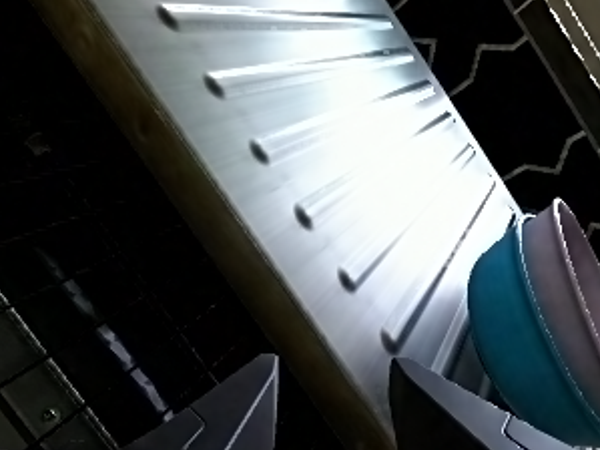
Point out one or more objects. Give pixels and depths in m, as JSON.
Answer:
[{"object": "mauve bowl", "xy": [586, 358], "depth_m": 0.167}, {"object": "blue bowl", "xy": [522, 352], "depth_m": 0.183}]

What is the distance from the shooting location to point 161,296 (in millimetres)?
331

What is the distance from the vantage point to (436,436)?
7.5 cm

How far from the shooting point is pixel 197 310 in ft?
1.138

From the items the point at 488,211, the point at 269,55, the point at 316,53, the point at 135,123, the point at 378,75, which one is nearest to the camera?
the point at 135,123

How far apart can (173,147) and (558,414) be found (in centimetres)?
17.8

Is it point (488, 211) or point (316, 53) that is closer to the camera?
point (316, 53)

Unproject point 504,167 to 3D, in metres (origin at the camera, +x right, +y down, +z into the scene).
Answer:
(0.219, -0.058, 0.512)

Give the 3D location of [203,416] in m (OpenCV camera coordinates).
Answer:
(-0.015, 0.030, 0.068)

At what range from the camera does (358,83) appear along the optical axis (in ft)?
0.886

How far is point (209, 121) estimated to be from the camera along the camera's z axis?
0.161 metres

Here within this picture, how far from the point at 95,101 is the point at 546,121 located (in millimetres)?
416

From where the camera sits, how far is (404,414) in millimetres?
90

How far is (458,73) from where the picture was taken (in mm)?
506

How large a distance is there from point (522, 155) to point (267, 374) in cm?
48.6

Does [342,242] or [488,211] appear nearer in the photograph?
[342,242]

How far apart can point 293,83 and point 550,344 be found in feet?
0.500

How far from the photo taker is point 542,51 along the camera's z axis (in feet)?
1.521
